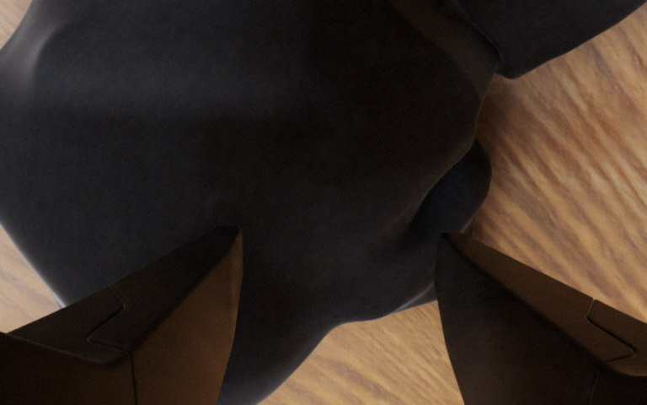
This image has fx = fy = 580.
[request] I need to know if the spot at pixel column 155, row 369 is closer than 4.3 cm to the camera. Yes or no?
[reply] no
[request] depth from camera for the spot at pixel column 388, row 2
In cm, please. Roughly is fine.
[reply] roughly 12 cm
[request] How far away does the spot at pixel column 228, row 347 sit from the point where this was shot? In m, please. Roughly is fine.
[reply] roughly 0.10 m
